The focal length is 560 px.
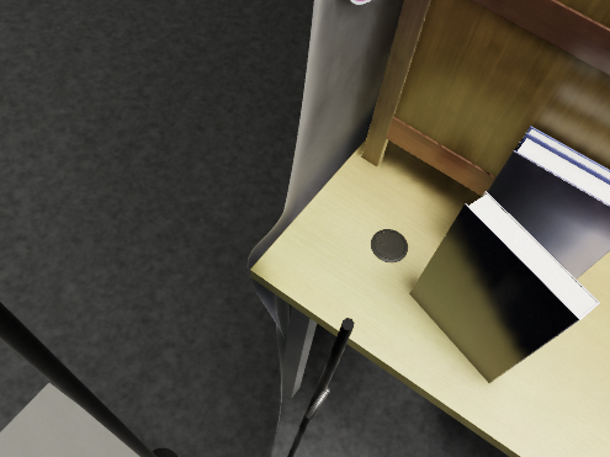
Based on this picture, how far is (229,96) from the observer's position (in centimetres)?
198.0

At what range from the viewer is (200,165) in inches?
71.82

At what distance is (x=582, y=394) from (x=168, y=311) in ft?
3.645

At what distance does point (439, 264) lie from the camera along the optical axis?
2.371 feet

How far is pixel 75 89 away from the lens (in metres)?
1.939

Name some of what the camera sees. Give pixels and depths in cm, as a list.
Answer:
- book [478, 293]: 68.2 cm

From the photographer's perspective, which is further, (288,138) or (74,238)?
(288,138)

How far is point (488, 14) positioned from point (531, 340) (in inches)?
14.90

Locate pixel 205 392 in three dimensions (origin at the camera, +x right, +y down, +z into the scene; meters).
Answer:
(-0.257, 0.427, 1.462)

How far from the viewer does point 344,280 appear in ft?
2.738

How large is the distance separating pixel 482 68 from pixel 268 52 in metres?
1.523

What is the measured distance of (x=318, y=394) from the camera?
1.827 ft

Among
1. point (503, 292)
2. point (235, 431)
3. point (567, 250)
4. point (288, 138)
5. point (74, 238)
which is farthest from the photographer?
point (288, 138)

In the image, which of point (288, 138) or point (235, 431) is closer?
point (235, 431)

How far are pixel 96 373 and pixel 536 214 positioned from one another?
1.198 meters

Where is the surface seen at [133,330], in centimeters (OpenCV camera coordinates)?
(-45.6, 27.6, 153.3)

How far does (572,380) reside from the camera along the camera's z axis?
2.559 feet

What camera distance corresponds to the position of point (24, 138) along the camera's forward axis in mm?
1822
